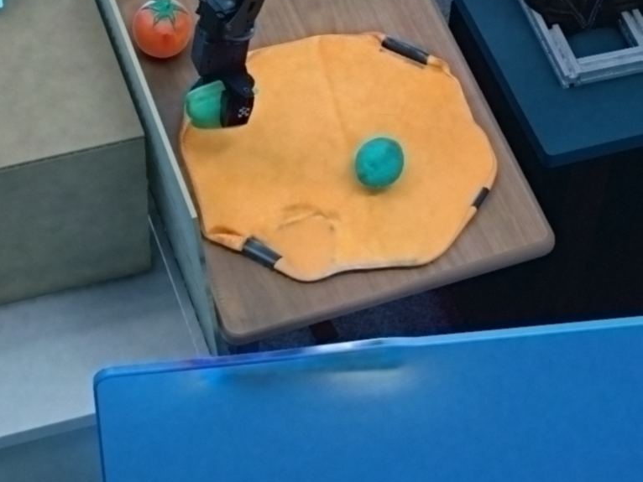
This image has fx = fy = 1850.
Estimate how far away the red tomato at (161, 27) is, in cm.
194.4
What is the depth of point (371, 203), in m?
1.784
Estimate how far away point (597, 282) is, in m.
2.495
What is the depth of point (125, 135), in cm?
171.5
